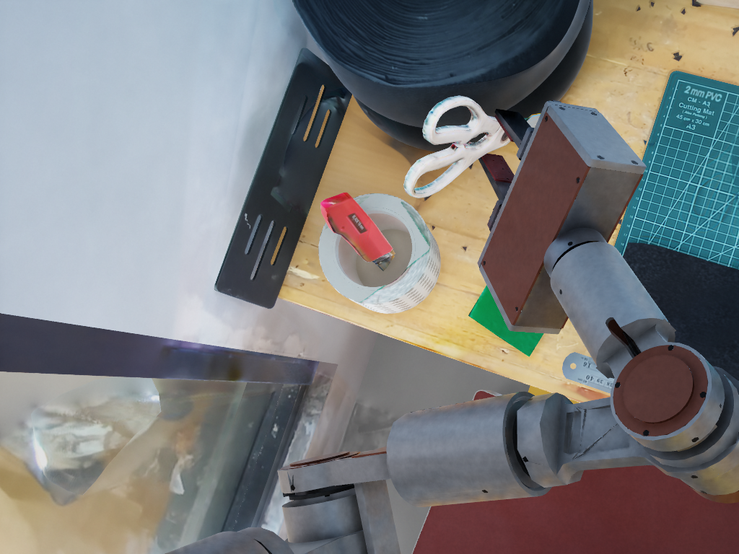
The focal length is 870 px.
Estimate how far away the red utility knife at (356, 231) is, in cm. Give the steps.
Real span ≈ 3.2 cm
Edges: (347, 241), (370, 218)
Apparent span = √((370 − 347)² + (241 − 218)²) = 33 px
Distance from the camera = focal length × real span / apparent span = 870 × 3.2 / 33 = 84.4 cm
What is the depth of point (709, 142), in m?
0.892
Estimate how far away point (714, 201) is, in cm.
88.3
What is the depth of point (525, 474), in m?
0.594
